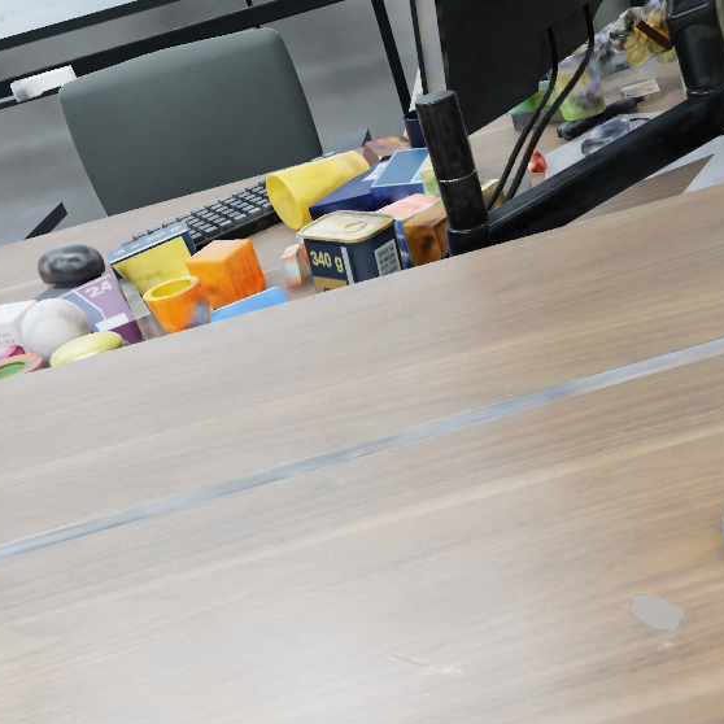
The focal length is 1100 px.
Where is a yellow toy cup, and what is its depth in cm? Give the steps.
Pixel: (295, 191)
Edge pixels: (273, 207), (366, 160)
Size in pixels = √((366 - 273)² + (207 - 160)²) = 104 px
Physical size ≈ 12.7 cm
Distance = focal length × physical size / size in pixels = 1100 × 12.7 / 104 = 134.3 cm
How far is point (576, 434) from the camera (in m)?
0.61
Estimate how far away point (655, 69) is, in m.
1.58
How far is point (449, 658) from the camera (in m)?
0.48
